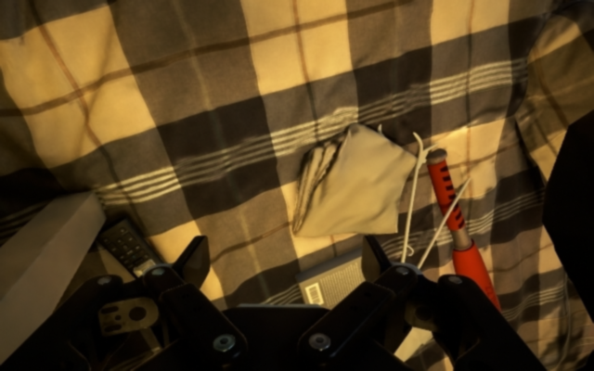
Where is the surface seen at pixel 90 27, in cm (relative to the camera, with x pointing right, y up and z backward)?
(-24.6, 18.9, -36.3)

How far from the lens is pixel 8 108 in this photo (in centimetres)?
36.2

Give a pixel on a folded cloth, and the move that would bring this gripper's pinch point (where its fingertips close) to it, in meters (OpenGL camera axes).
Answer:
(359, 193), offset (0.119, 0.019, -0.362)

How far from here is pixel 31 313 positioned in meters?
0.249

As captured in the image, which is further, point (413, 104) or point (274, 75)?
point (413, 104)

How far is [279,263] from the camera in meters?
0.572

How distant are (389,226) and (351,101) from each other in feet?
0.857

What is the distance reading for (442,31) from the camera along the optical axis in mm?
511

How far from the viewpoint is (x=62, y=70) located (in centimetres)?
36.5

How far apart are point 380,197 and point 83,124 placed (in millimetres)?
473

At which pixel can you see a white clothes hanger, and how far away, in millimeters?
[424,152], 584 millimeters

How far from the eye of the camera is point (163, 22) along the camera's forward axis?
1.250ft

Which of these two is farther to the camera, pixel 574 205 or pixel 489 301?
pixel 489 301

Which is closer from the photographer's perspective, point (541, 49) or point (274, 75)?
point (274, 75)

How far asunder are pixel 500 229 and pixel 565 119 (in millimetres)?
271

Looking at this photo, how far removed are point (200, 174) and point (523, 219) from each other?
738mm

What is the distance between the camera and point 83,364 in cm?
8.0

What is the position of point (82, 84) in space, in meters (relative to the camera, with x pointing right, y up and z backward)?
(-0.270, 0.126, -0.382)

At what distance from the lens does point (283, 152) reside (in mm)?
496
